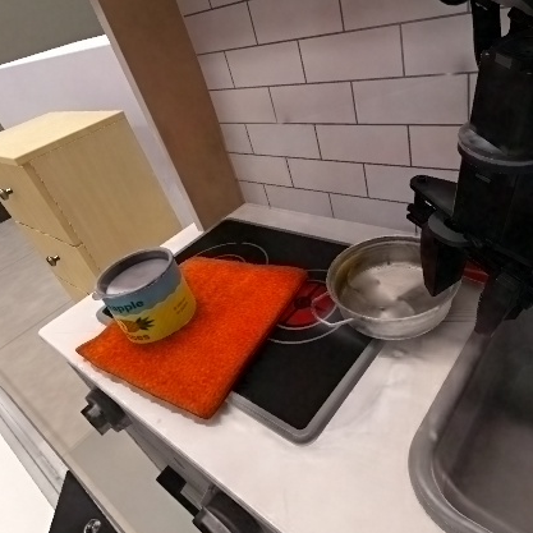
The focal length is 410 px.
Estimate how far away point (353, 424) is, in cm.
25.7
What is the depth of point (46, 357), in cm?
124.4
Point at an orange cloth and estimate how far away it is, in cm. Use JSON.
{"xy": [238, 317], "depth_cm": 33.8}
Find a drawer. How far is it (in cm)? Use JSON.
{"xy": [33, 196], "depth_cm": 74.8}
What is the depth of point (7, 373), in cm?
122.4
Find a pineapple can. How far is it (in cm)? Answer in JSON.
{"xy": [160, 316], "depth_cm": 32.8}
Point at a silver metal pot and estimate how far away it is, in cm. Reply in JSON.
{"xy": [371, 267], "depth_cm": 35.8}
